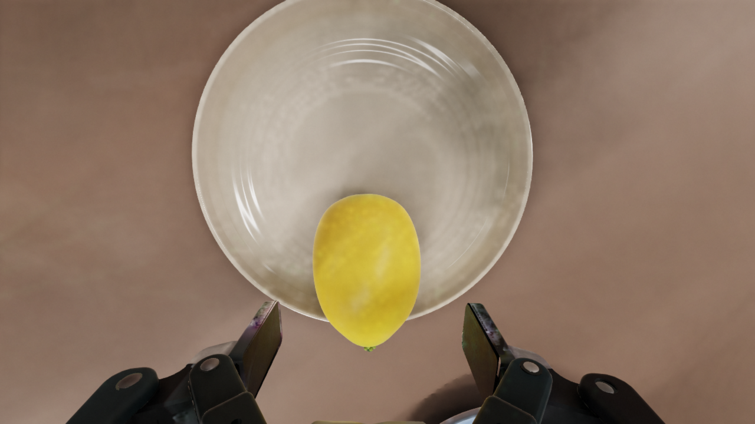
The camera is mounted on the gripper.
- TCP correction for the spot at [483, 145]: right by 0.071 metres, up by 0.077 metres
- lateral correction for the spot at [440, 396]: right
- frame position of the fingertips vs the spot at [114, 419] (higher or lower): higher
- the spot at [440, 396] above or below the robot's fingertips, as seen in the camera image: below
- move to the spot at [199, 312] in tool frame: left by 0.133 metres, down by 0.049 metres, forward by 0.070 metres
